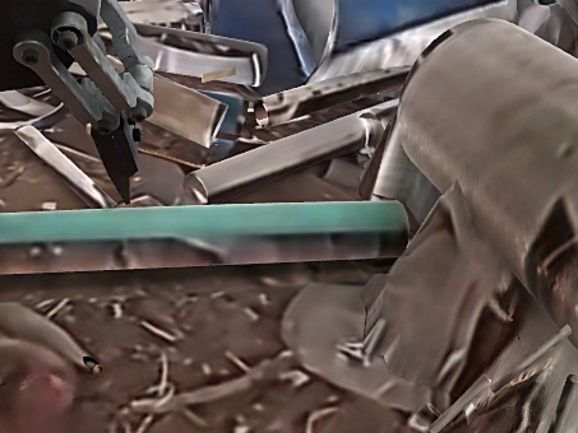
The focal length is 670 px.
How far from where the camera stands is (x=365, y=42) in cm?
46.2

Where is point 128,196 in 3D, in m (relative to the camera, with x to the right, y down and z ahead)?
(-0.066, -0.008, 0.269)

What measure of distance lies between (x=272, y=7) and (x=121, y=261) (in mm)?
335

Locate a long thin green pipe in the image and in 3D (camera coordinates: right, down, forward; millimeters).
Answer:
(269, 232), at (-10, 8, 337)

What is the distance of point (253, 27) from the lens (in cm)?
56.8

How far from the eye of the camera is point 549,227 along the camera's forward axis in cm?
24.1

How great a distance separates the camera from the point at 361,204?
14.18 inches

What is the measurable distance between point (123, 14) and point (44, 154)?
0.230 meters

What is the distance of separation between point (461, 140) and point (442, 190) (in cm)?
4.2

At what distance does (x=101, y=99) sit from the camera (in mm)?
214

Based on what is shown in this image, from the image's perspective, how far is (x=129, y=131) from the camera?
0.237 m

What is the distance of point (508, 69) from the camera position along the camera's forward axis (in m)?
0.288

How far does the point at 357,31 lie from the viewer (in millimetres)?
454

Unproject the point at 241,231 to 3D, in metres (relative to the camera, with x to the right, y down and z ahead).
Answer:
(-0.023, 0.007, 0.333)
